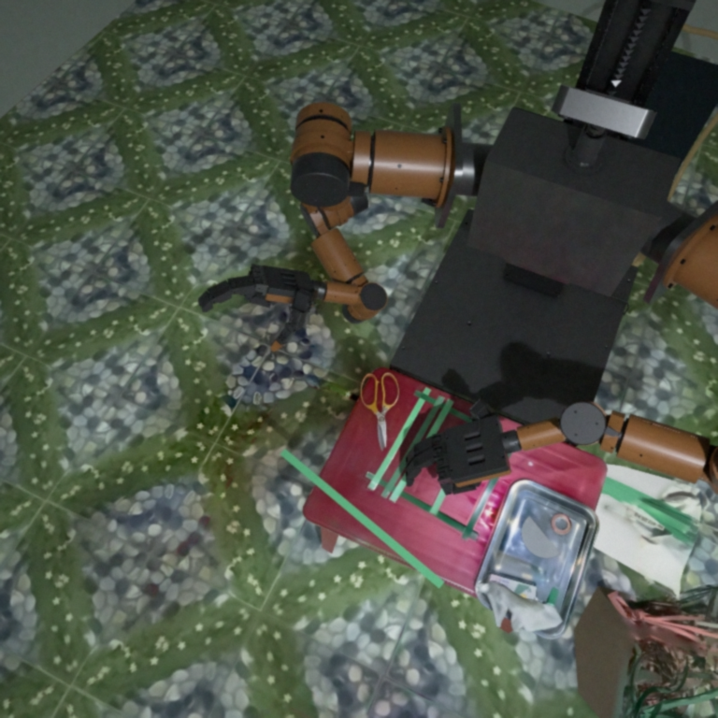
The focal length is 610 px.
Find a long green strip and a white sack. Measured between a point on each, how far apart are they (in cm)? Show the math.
Long green strip: at (334, 495), depth ≈ 143.5 cm
White sack: at (629, 545), depth ≈ 179.1 cm
Difference in the image plane ≈ 88.0 cm
Depth difference = 179.1 - 143.5 = 35.6 cm
Straight-line distance = sqrt(difference in the image plane^2 + depth difference^2) = sqrt(88.0^2 + 35.6^2) = 94.9 cm
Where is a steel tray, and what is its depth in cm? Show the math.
Position in the image: (568, 579)
Edge pixels: (490, 542), (584, 576)
Apparent size = sqrt((584 - 490)^2 + (576 - 542)^2) = 100 px
Real size ≈ 20.9 cm
Depth = focal length * real size / apparent size = 610 * 20.9 / 100 = 127.5 cm
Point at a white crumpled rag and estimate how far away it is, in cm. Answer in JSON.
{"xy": [530, 622], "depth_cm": 126.3}
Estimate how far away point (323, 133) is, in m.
1.242
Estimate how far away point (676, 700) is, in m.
1.544
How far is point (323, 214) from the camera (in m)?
1.567
